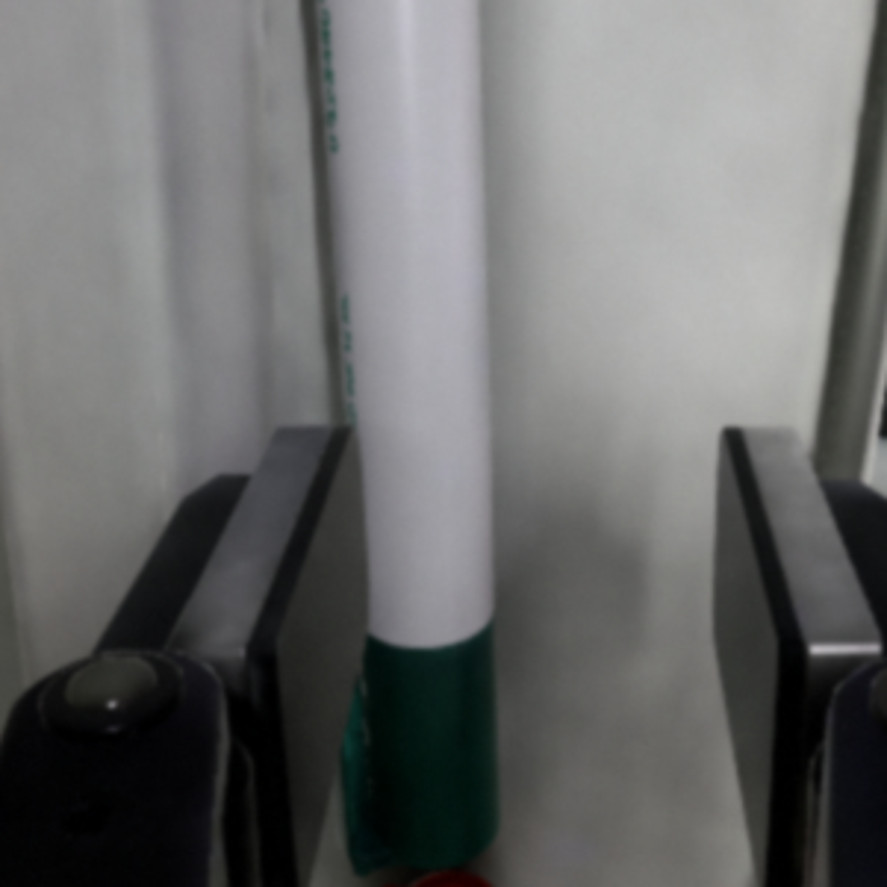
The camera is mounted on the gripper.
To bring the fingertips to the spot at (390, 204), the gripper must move 0.017 meters left, 0.018 meters up and 0.036 meters forward.
